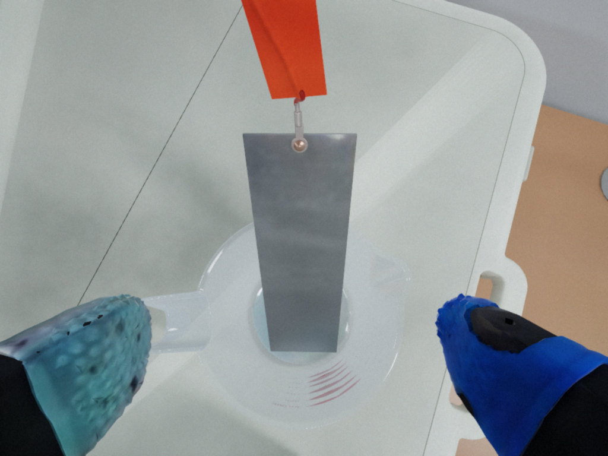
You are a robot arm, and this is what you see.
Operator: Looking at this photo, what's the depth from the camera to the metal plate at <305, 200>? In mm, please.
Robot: 143 millimeters or so.
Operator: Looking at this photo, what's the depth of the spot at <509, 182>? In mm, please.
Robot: 252 millimeters or so.
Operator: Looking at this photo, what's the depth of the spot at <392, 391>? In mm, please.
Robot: 215 millimeters or so.
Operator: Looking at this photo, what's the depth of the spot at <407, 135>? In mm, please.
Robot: 262 millimeters or so.
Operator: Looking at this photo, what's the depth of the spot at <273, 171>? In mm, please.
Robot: 135 millimeters or so.
